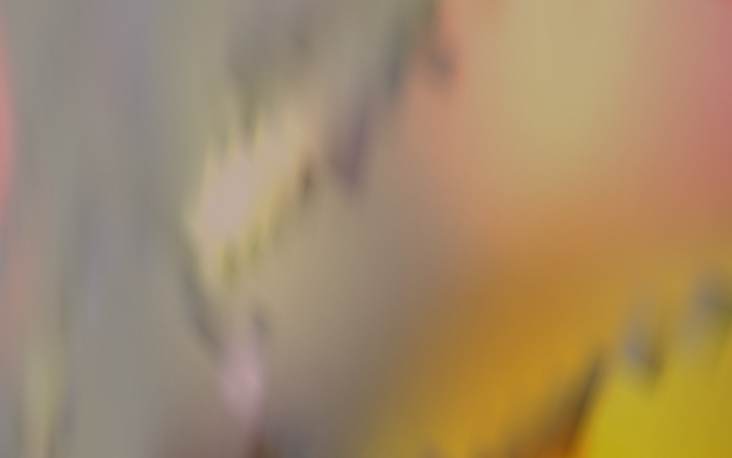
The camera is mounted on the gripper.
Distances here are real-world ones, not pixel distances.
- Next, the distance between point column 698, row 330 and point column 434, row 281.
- 6 mm.
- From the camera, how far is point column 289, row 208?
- 29 mm.
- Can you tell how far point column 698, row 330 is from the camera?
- 25 mm.
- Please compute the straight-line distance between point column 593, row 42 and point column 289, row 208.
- 8 mm.
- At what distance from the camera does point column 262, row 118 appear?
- 29 mm.
